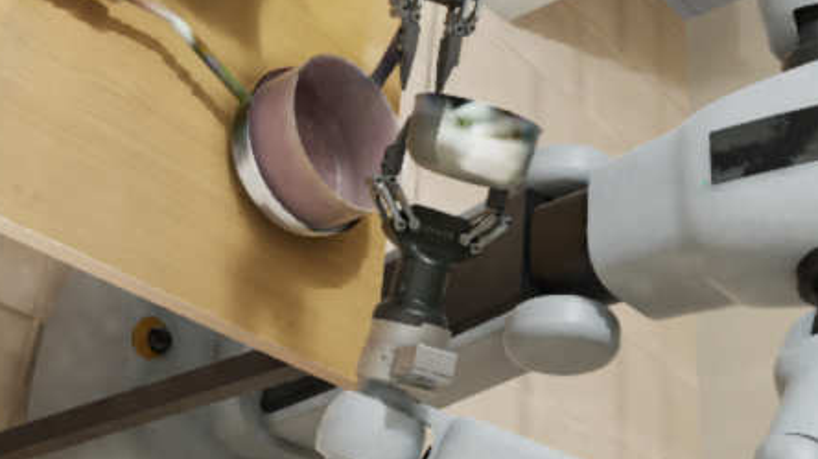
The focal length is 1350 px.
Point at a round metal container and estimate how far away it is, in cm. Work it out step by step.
Position in the image: (485, 155)
Edge pixels: (409, 124), (532, 159)
Size in pixels = sqrt((532 - 409)^2 + (159 - 124)^2) = 128 px
Actual size ≈ 11.6 cm
Distance from the camera = focal length * actual size / size in pixels = 1350 * 11.6 / 128 = 122.3 cm
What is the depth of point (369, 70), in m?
1.70
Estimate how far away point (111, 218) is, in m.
1.29
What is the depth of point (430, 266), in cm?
123.5
